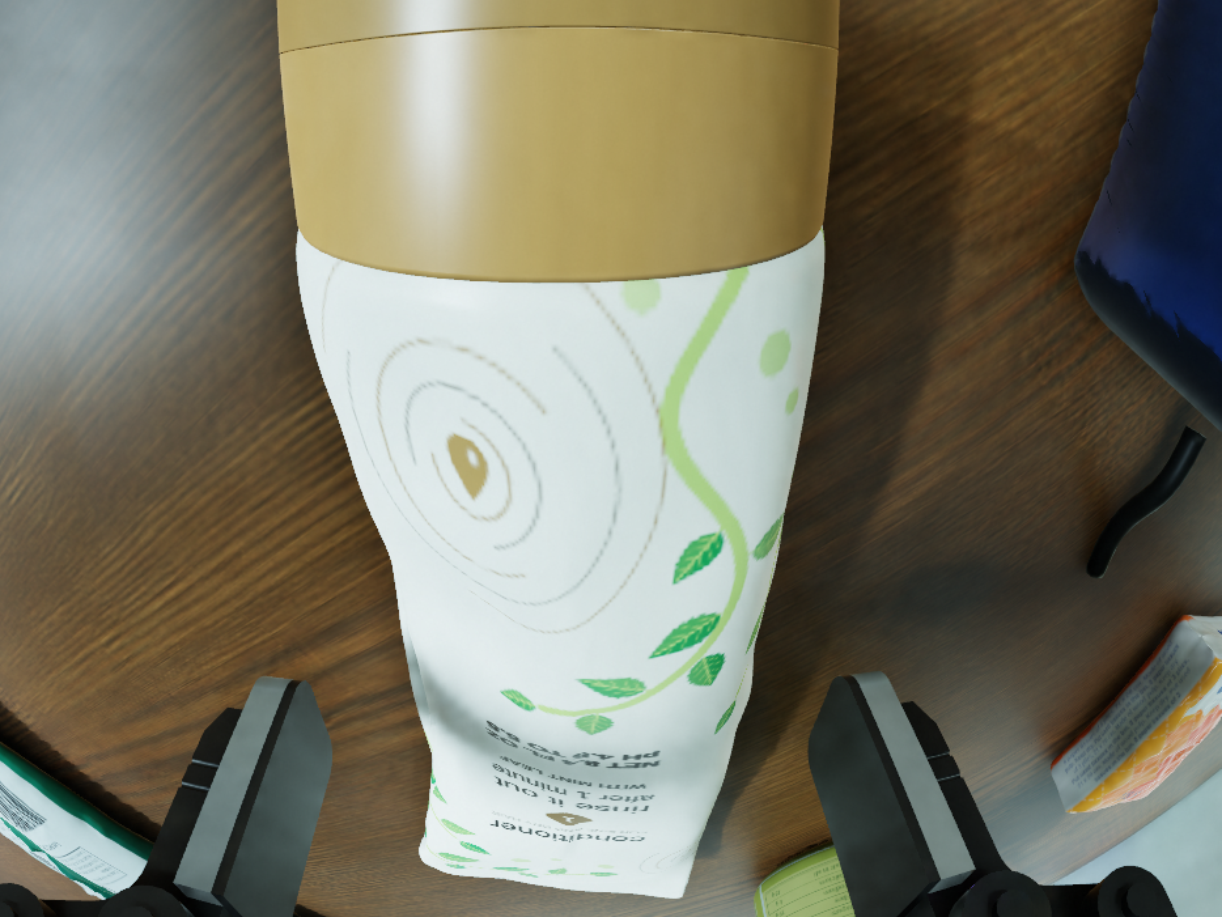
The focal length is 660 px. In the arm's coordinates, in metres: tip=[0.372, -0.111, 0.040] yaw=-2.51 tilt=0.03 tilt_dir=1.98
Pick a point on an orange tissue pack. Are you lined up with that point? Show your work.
Orange tissue pack: pixel (1182, 661)
Spot straight below the gripper: (571, 618)
Gap right in the image: about 0.172 m
Gap up in the image: about -0.032 m
Image right, in the arm's axes = (cos(yaw), sin(yaw)) = (cos(-2.51), sin(-2.51)) = (-0.807, -0.590)
Image up, in the arm's axes = (-sin(yaw), cos(yaw)) = (0.590, -0.807)
Move = gap right * image right + gap up * image up = 0.172 * (-0.807, -0.590) + (-0.032) * (0.590, -0.807) = (-0.158, -0.076) m
Goal = tip + move = (0.372, -0.111) + (-0.158, -0.076) = (0.214, -0.187) m
Length of the move = sqrt((-0.158)^2 + (-0.076)^2) = 0.175 m
Lined up (within 0.02 m)? 0.175 >= 0.02, so no
